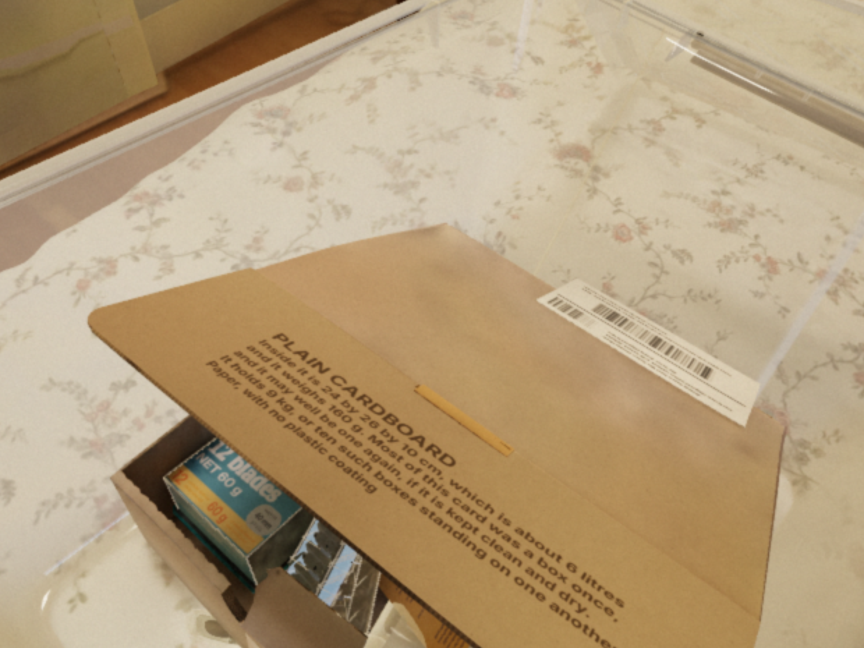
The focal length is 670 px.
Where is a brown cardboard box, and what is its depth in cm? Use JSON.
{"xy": [514, 517], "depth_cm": 25.4}
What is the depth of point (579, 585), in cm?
23.4
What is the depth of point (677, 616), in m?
0.24
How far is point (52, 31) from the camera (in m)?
1.72
